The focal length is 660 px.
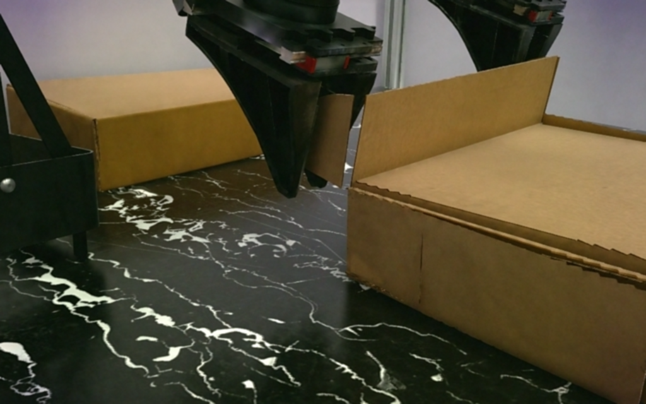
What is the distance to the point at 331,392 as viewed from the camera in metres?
0.31

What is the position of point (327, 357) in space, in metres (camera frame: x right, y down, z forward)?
(0.002, 0.079, 0.334)

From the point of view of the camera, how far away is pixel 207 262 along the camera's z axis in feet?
1.43

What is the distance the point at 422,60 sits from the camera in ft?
3.73

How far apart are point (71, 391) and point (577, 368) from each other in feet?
0.78

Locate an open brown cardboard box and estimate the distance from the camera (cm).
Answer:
(484, 180), 40.6 cm

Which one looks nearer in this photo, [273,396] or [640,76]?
[273,396]

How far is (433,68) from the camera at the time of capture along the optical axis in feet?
3.69

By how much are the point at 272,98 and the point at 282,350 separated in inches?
5.60

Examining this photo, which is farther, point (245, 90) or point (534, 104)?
point (534, 104)

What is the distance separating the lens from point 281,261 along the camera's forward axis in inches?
17.33

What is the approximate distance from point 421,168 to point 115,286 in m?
0.20

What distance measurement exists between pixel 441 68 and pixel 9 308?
0.88 meters

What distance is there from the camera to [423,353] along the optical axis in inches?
13.38

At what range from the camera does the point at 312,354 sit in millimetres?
337

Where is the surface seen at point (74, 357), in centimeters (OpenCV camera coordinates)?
(-12.4, 7.7, 32.9)

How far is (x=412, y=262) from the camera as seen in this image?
0.37m

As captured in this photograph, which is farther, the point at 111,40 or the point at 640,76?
the point at 640,76
